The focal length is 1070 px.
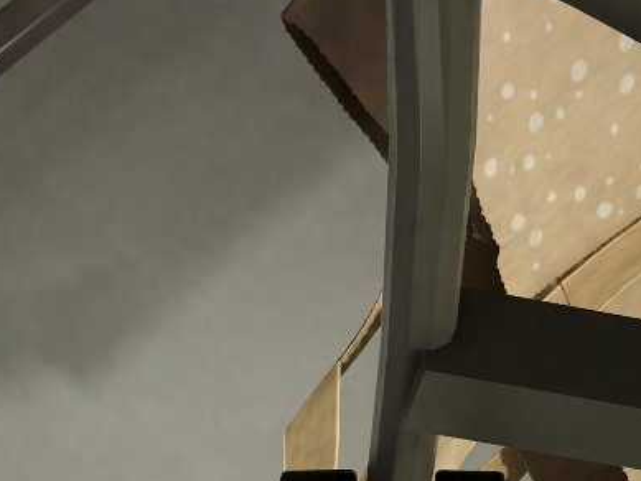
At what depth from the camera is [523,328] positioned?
85 mm

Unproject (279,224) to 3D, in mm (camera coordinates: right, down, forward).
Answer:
(-27, -10, 698)

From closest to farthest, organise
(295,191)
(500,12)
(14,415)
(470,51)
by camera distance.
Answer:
1. (470,51)
2. (500,12)
3. (14,415)
4. (295,191)

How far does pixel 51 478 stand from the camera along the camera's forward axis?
63.4 centimetres

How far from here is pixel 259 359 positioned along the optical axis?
0.658 metres

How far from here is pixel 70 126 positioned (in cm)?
74.1

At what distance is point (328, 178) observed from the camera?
27.98 inches

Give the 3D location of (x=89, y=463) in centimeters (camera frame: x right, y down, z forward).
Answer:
(-13.4, 12.9, 63.6)

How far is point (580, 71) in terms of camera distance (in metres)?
0.235

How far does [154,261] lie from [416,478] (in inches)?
23.99

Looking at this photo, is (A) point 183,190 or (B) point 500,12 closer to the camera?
(B) point 500,12

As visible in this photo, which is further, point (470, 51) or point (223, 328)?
point (223, 328)

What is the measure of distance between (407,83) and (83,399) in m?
0.614

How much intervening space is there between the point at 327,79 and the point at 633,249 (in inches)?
3.53

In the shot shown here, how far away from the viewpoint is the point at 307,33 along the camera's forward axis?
23.4 cm

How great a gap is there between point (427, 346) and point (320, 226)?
2.014ft

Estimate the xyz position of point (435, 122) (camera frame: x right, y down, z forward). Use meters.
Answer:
(0.007, -0.008, 0.068)

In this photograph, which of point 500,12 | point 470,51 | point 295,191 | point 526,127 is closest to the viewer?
point 470,51

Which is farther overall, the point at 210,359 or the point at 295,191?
the point at 295,191

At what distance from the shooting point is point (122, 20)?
0.778 meters

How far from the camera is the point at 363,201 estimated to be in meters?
0.701

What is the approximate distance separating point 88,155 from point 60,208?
0.042m

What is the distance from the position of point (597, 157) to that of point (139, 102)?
1.766 feet
